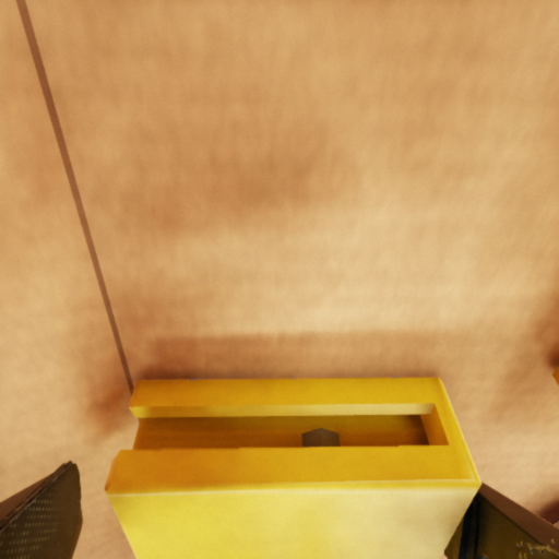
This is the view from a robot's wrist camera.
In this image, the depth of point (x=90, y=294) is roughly 3.0 inches.
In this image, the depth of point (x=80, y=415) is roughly 3.5 inches.
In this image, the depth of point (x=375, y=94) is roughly 2.3 inches.
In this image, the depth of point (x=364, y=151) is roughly 2.4 inches.
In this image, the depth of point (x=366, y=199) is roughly 2.6 inches.
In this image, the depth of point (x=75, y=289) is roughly 2.9 inches.
